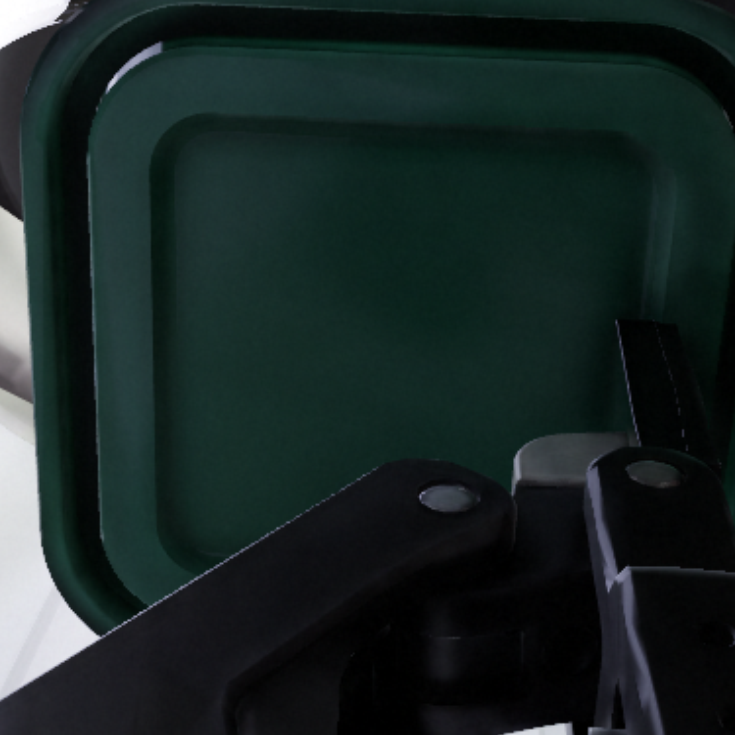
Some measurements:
* **point x=555, y=432 distance from lens:** 6.8 inches
* **point x=353, y=265 distance from lens:** 6.5 inches
* **point x=240, y=34 distance from lens:** 6.2 inches
* **point x=173, y=636 distance from lens:** 4.0 inches
* **point x=714, y=504 distance from lens:** 4.7 inches
* **point x=588, y=12 distance from lens:** 5.9 inches
* **point x=592, y=596 to point x=353, y=265 dist:** 2.2 inches
